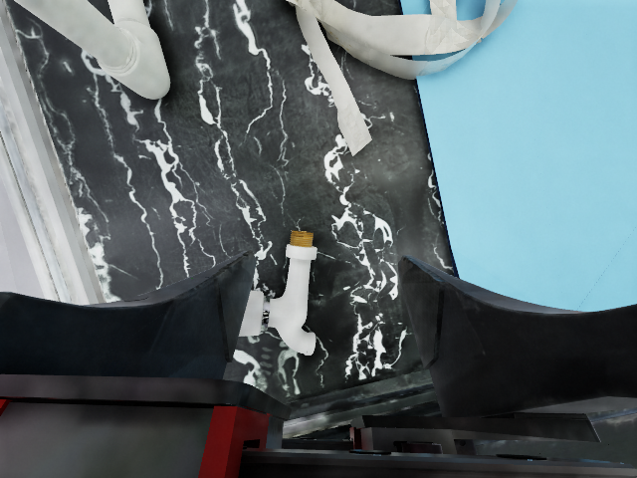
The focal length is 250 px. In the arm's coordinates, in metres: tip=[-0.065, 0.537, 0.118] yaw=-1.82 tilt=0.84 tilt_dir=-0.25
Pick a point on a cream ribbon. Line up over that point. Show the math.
Cream ribbon: at (392, 38)
Going straight down, the gripper lands at: (325, 238)
Error right in the image ≈ 0.054 m
Error up in the image ≈ 0.160 m
Image right, in the arm's axes = (cos(yaw), sin(yaw)) = (cos(-1.82), sin(-1.82)) = (-0.247, -0.969)
Image up, in the arm's axes = (-sin(yaw), cos(yaw)) = (0.969, -0.247)
Move = error right × image right + error up × image up = 0.054 × (-0.247, -0.969) + 0.160 × (0.969, -0.247) = (0.142, -0.092) m
Target = tip + move = (-0.065, 0.537) + (0.142, -0.092) = (0.077, 0.445) m
Length of the move = √(0.142² + (-0.092)²) = 0.169 m
Lined up before the move (within 0.02 m)? 0.169 ≥ 0.02, so no
